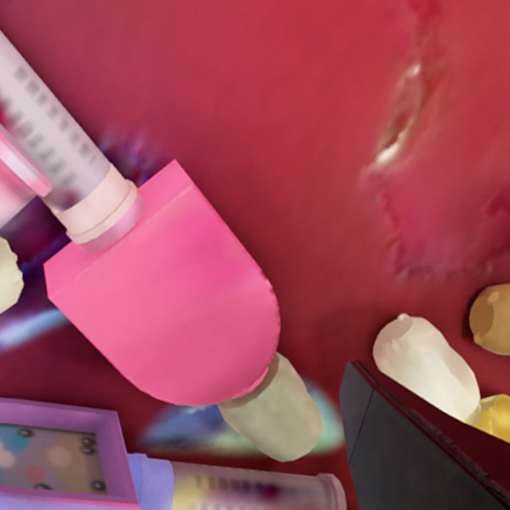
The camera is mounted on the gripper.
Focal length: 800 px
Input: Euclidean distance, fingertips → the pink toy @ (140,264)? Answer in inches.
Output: 3 inches
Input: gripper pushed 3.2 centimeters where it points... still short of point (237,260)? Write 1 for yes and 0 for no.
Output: 1
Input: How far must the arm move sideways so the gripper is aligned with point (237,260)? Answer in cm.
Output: right: 2 centimeters
